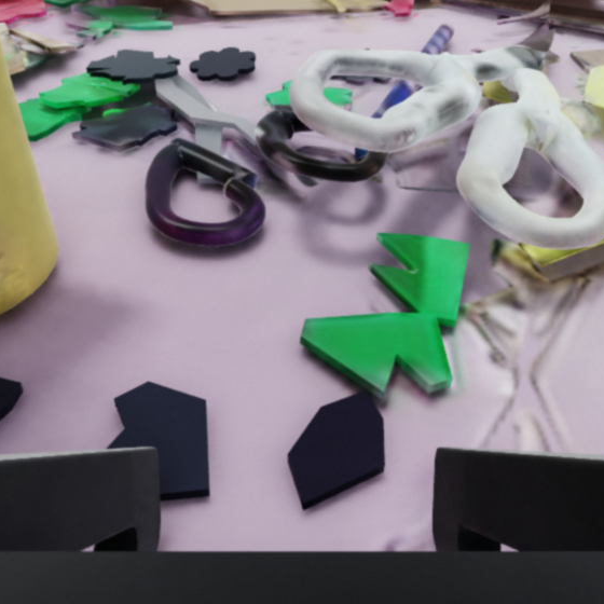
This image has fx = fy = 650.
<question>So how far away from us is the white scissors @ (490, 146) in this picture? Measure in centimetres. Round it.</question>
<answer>16 centimetres</answer>
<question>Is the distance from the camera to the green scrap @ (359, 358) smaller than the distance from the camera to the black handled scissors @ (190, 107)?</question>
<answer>yep</answer>
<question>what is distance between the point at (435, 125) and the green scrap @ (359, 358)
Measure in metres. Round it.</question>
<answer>0.07 metres</answer>
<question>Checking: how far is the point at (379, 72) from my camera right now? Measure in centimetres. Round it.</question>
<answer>19 centimetres</answer>
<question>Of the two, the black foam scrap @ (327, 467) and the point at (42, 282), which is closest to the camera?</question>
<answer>the black foam scrap @ (327, 467)</answer>
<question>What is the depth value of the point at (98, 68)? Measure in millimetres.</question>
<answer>251 millimetres</answer>
